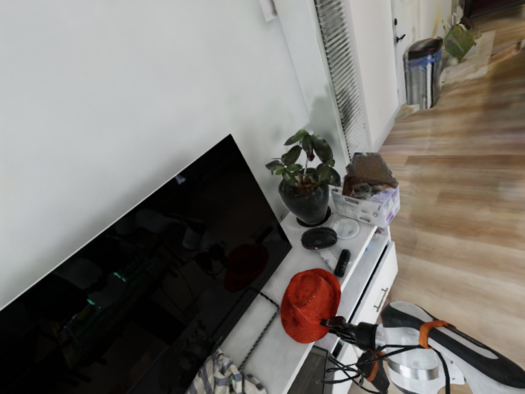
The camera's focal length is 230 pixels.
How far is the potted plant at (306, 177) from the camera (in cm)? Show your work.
Physical size ~ 30.2 cm
Edges: (282, 202), (332, 152)
Size in the image = sqrt((332 - 282)**2 + (202 - 152)**2) = 71 px
Distance = focal length * physical size / size in the image = 230 * 30.2 / 71 = 97.8 cm
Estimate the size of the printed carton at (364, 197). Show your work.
Physical size ~ 28.0 cm
Edges: (350, 217), (388, 167)
Size in the image = sqrt((388 - 350)**2 + (217 - 167)**2) = 63 px
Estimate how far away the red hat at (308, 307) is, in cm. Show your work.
Physical size ~ 27.4 cm
Edges: (297, 341), (321, 268)
Size in the image = sqrt((321 - 297)**2 + (341 - 268)**2) = 77 px
Distance = focal length * physical size / size in the image = 230 * 27.4 / 77 = 81.8 cm
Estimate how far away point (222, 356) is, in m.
0.76
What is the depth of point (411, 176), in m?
1.95
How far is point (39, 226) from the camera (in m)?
0.63
